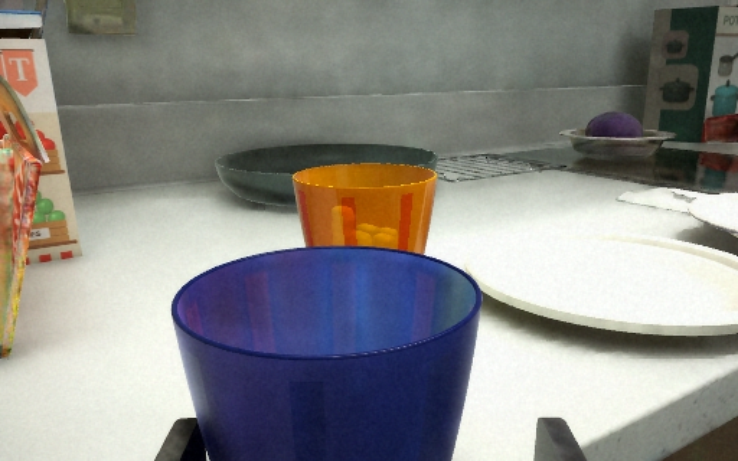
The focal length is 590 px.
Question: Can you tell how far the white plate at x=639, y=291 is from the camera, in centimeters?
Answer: 36.1

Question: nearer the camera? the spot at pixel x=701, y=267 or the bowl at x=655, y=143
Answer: spot at pixel x=701, y=267

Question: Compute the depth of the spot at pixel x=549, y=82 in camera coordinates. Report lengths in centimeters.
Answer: 107.8

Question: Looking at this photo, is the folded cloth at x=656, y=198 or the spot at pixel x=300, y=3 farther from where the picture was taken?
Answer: spot at pixel x=300, y=3

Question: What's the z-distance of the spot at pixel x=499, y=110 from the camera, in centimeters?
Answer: 100.9

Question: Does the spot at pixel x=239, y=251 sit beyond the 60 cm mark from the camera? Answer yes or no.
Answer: no

